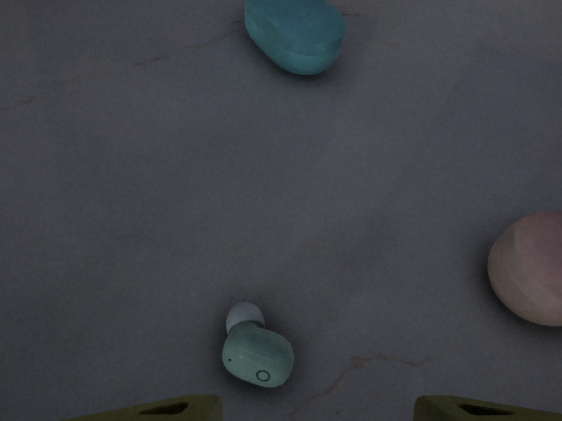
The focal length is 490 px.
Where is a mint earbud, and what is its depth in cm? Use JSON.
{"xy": [265, 350], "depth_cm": 14.4}
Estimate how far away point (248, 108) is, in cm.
23.4
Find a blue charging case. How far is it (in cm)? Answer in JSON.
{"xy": [290, 6], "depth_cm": 24.7}
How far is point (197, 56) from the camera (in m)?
0.25
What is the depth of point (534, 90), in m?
0.30
